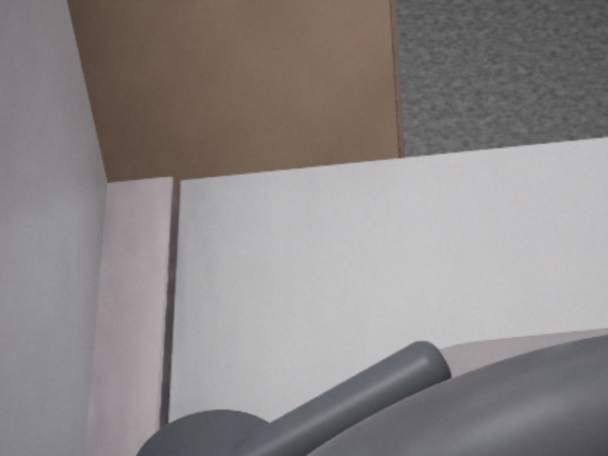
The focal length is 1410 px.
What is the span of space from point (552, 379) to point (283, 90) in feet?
0.853

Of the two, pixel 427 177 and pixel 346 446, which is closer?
pixel 346 446

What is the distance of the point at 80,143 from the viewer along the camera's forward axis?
0.374 meters

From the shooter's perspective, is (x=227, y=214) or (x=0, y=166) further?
(x=227, y=214)

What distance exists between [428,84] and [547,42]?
176 millimetres

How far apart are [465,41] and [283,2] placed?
1479 mm

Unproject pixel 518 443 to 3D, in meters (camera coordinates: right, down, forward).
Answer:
(0.022, 0.022, 0.144)

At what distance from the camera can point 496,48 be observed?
1812 millimetres

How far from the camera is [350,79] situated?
1.303 feet

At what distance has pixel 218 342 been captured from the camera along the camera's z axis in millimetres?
361

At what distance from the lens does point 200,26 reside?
384 millimetres

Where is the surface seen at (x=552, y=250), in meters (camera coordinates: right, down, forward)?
(0.067, 0.006, 0.377)

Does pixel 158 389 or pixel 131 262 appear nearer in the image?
pixel 158 389

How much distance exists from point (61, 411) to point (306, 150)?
13.1 centimetres

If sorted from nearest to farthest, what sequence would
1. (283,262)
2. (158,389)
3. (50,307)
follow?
(50,307), (158,389), (283,262)

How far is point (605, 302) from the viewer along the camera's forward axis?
0.360m

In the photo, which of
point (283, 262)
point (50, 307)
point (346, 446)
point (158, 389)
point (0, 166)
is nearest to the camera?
point (346, 446)

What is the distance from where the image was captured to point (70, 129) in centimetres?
36.1

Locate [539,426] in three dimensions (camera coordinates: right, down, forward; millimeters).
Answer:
(24, 20, 144)

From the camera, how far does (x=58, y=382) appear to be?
1.020 feet

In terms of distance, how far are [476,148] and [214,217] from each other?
127.2 cm

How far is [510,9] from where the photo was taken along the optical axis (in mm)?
1883

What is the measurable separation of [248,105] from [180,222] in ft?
0.127
